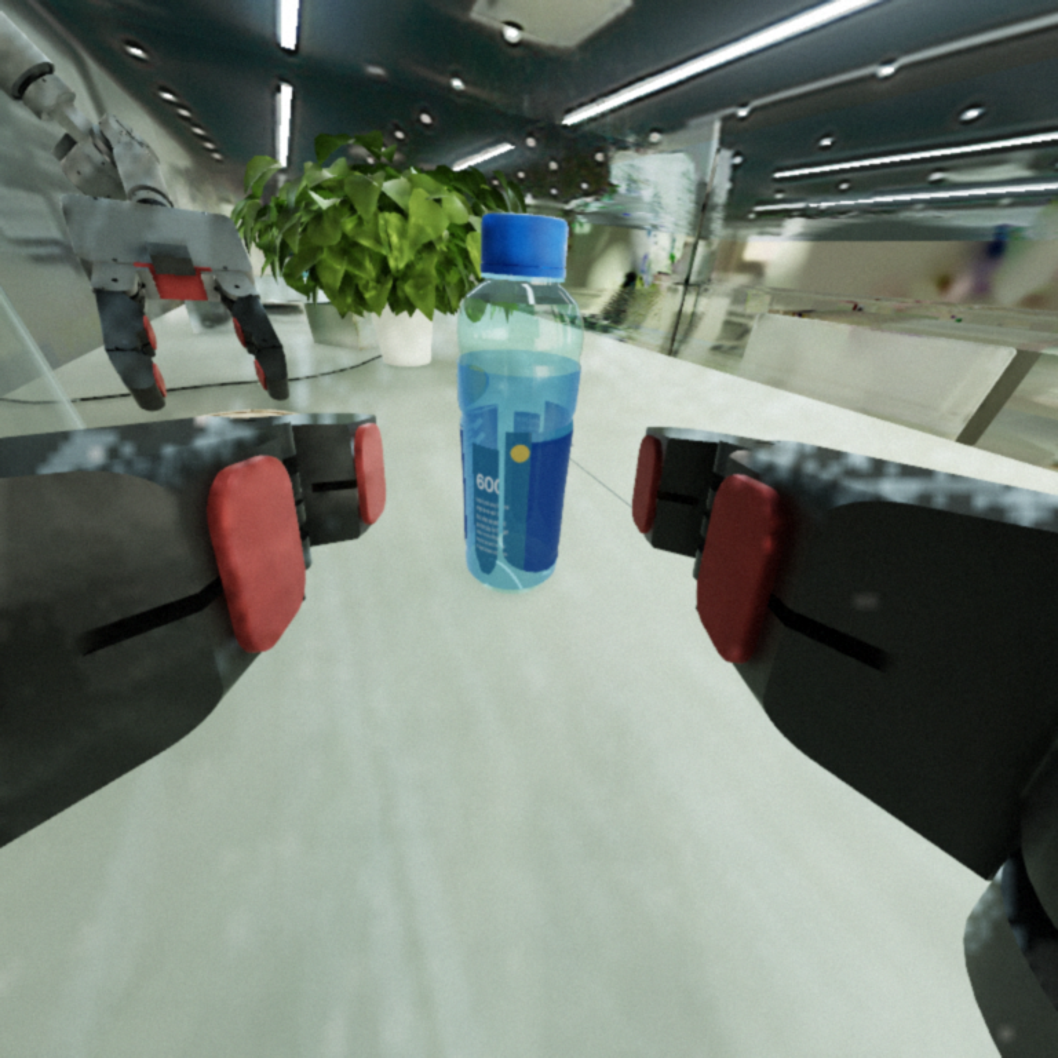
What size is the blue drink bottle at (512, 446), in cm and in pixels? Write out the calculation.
Actual size ≈ 17.8 cm
Endpoints: (502, 593), (524, 276)
Size in pixels = sqrt((524 - 502)^2 + (593 - 276)^2) = 318 px
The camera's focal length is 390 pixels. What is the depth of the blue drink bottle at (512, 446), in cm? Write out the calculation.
Depth = focal length * actual size / size in pixels = 390 * 17.8 / 318 = 21.8 cm
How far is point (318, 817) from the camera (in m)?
0.159
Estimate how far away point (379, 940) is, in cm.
13.2
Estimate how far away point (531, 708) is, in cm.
20.3
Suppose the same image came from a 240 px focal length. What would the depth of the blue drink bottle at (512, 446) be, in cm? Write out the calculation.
Depth = focal length * actual size / size in pixels = 240 * 17.8 / 318 = 13.4 cm
